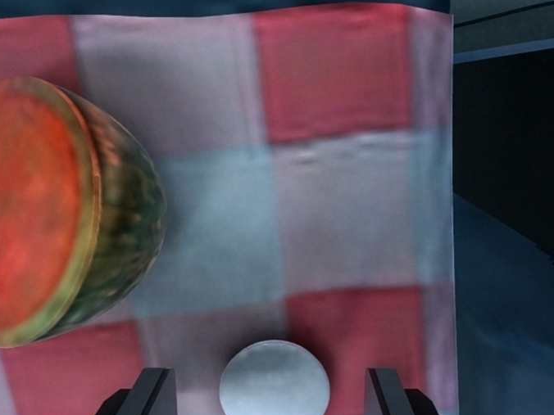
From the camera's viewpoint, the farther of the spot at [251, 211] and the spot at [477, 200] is the spot at [477, 200].
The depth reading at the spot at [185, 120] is 0.12 meters.
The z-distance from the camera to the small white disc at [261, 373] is 0.13 meters.
